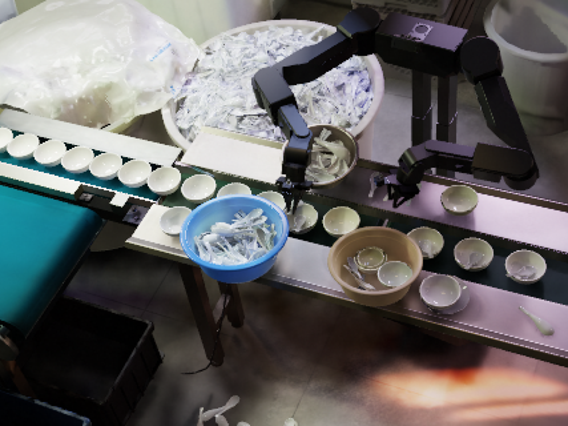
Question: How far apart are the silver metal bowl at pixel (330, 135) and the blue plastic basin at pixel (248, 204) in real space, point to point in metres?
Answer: 0.40 metres

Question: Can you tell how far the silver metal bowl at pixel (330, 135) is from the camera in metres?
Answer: 3.12 metres

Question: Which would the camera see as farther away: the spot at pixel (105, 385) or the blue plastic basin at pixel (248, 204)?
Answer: the spot at pixel (105, 385)

